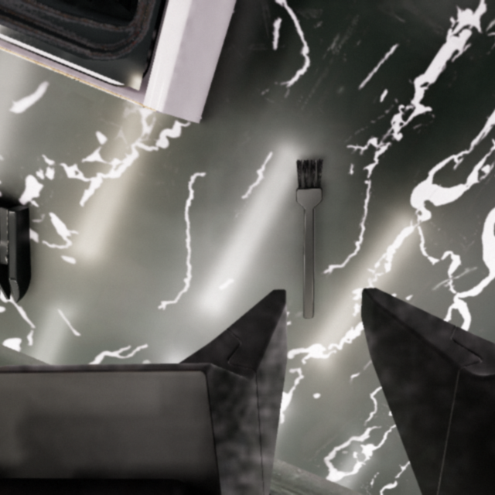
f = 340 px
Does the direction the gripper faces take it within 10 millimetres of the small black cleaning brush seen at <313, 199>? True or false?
false

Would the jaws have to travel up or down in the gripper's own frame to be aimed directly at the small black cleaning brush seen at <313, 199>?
up

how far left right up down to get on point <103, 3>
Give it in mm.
69 millimetres to the left, then 90 millimetres up

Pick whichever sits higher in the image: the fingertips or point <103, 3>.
point <103, 3>

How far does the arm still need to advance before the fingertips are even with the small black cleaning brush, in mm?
around 60 millimetres

